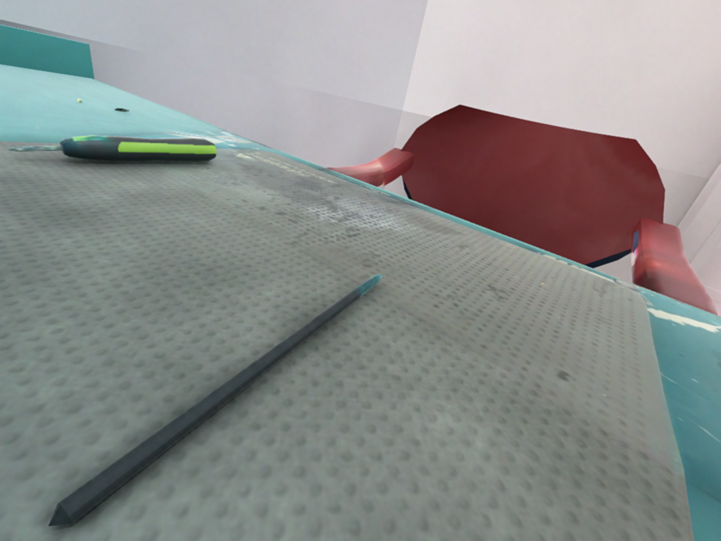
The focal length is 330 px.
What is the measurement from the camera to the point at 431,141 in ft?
2.952

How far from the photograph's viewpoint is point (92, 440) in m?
0.063

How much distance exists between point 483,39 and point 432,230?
1.515 m

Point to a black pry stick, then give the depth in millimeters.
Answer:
(71,504), 50 millimeters

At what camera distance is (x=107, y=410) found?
68mm

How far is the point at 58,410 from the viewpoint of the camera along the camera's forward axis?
6.6 centimetres

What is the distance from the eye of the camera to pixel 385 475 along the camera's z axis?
6.8 cm

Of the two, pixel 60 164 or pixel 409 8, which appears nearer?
pixel 60 164

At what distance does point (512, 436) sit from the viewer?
8.3 cm

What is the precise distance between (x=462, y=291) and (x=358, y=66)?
4.593ft

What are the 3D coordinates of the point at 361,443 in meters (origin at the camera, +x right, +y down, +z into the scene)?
(0.000, 0.039, 0.073)

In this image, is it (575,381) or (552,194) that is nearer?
(575,381)

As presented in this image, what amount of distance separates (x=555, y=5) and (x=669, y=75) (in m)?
0.455

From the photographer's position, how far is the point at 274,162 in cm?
31.1

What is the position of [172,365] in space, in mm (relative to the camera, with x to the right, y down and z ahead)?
(-47, 24, 82)

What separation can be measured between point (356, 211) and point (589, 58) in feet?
4.651

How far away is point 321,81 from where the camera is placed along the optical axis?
1.186m

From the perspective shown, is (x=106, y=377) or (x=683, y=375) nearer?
(x=106, y=377)
